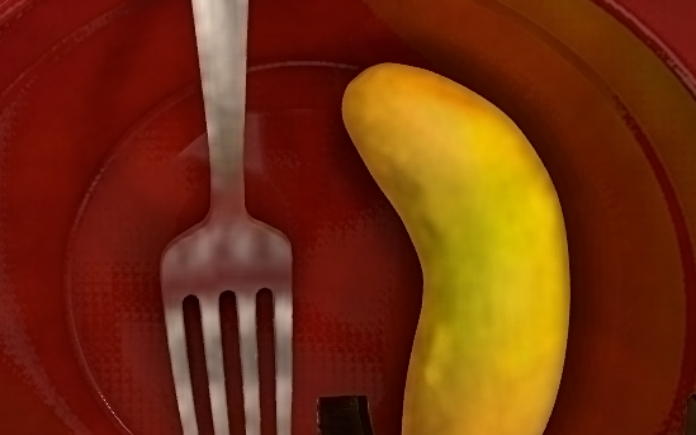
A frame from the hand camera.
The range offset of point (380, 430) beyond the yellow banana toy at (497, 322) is 35 millimeters.
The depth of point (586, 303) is 231 millimeters.
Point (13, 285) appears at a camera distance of 222 millimeters.
